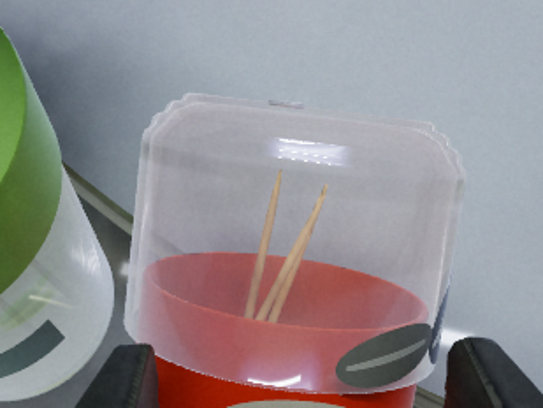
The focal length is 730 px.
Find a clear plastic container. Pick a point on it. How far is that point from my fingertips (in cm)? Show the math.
Where the fingertips would meet: pixel (301, 367), depth: about 10.1 cm
Clear plastic container: pixel (285, 192), depth: about 9.0 cm
Forward = object depth - fingertip depth = 9.0 - 10.1 = -1.1 cm
Right of the fingertips: about -0.3 cm
Down from the fingertips: about -2.4 cm
Total distance = sqrt(forward^2 + right^2 + down^2) = sqrt((-1.1)^2 + (-0.3)^2 + (-2.4)^2) = 2.7 cm
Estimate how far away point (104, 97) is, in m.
0.162
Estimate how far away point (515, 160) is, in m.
0.155
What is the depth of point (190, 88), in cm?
16.2
